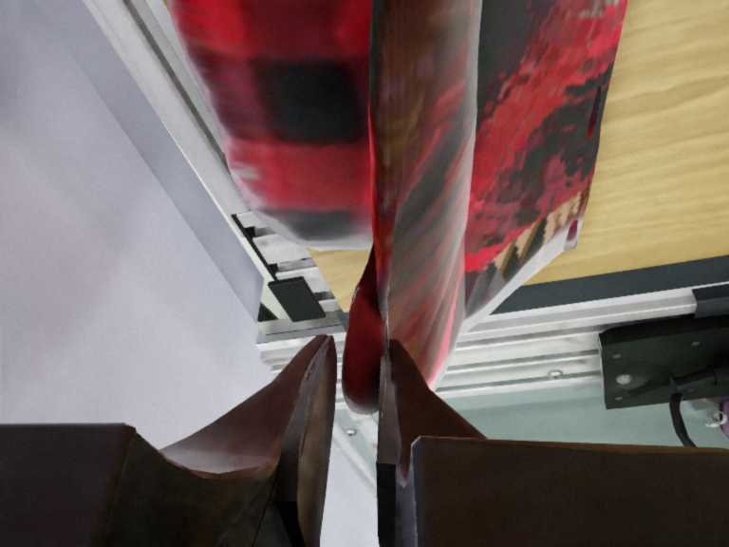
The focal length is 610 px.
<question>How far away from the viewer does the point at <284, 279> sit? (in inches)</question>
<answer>13.8 in from the camera.</answer>
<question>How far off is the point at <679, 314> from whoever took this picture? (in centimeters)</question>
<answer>Estimated at 33.5 cm.</answer>
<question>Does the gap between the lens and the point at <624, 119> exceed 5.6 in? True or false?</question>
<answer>true</answer>
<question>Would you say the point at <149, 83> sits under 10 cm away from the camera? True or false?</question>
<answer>false</answer>
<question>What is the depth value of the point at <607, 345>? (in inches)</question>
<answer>Roughly 13.0 in.</answer>
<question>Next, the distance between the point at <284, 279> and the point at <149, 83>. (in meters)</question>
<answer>About 0.133 m.</answer>
